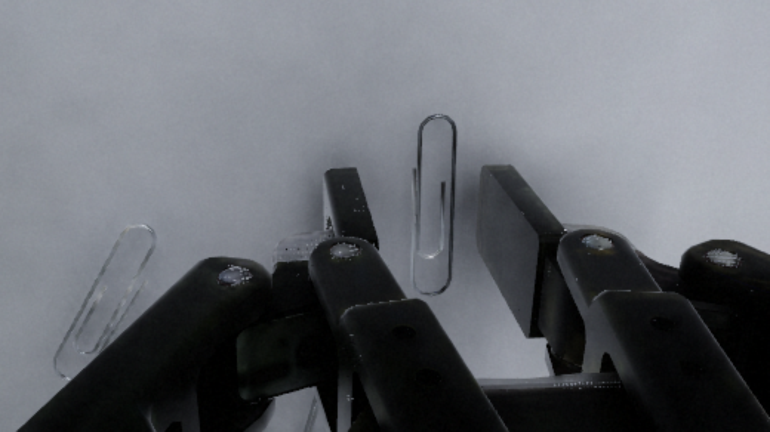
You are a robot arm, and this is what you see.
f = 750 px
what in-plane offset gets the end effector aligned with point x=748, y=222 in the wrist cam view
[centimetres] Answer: right 8.5 cm, down 1.1 cm
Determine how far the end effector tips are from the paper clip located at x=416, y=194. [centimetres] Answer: 0.6 cm
